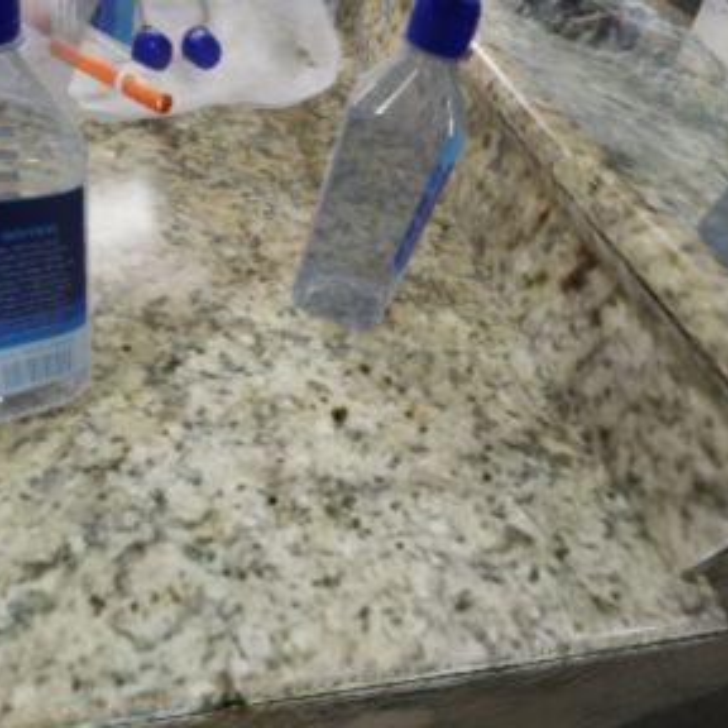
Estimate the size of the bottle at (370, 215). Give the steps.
Physical size ≈ 15.1 cm
Endpoints: (333, 320), (430, 53)
Size in the image = √((430 - 333)² + (320 - 53)²) = 284 px
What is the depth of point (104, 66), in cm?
49.0
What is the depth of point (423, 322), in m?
0.394
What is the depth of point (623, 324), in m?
0.333
